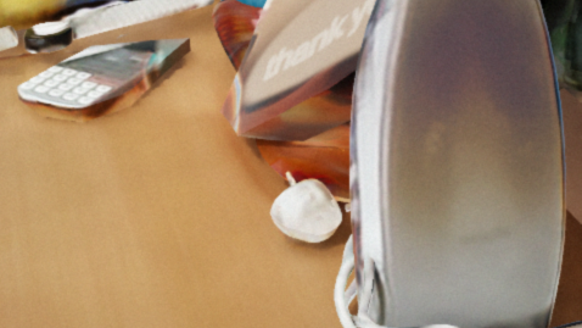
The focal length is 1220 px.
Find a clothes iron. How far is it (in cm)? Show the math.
Location: (488, 170)
Opposite edges: (349, 174), (564, 154)
Apparent size = √((564 - 349)² + (174 - 154)²) = 216 px
True size ≈ 10.7 cm
Distance from the camera = focal length × true size / apparent size = 1220 × 10.7 / 216 = 60.4 cm
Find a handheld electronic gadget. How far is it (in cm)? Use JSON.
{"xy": [123, 82], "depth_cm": 95.4}
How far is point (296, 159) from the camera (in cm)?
79.5
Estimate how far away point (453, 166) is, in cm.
60.8
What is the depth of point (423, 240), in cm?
62.4
